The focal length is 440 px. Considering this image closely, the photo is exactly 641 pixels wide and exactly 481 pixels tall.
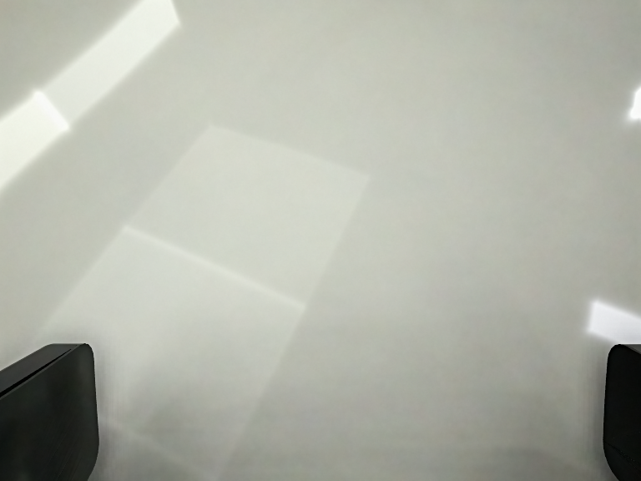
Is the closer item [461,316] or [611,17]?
[461,316]

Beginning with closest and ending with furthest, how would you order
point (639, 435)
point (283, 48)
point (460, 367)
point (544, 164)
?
point (639, 435)
point (460, 367)
point (544, 164)
point (283, 48)

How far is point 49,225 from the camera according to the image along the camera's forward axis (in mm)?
103

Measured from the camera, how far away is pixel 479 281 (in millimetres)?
96

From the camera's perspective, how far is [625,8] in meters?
0.137

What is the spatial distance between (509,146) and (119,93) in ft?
0.348

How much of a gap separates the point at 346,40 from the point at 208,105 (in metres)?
0.046

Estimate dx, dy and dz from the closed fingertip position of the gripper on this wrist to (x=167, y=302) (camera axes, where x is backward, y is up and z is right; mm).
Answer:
(-7, 13, -38)

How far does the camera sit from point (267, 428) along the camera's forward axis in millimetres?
82

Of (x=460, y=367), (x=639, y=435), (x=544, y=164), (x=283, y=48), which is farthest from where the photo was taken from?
(x=283, y=48)

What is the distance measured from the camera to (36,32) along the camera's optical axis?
0.448 feet

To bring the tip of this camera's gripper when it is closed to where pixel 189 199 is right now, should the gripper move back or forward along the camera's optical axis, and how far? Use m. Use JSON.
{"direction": "forward", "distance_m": 0.019}

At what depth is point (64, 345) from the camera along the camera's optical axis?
0.229ft

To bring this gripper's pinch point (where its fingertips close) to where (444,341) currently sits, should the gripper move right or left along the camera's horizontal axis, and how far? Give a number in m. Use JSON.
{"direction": "right", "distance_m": 0.020}

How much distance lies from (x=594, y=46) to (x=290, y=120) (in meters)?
0.092

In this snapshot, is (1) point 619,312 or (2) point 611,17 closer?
(1) point 619,312

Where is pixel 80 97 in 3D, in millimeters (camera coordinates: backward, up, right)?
(-123, 40, -67)

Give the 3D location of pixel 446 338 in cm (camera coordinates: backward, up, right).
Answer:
(-9.0, -2.0, 2.5)

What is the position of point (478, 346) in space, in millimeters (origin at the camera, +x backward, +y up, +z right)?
(-89, -21, 32)

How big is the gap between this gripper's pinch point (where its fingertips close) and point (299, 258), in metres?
0.027

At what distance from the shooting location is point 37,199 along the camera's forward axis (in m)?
0.107

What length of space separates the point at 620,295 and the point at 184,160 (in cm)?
10.5

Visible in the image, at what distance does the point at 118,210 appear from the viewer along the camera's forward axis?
0.105m

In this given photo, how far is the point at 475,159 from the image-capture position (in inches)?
4.37

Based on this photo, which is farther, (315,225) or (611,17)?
(611,17)

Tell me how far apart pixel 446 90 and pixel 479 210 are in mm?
38

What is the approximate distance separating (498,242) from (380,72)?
0.194 feet
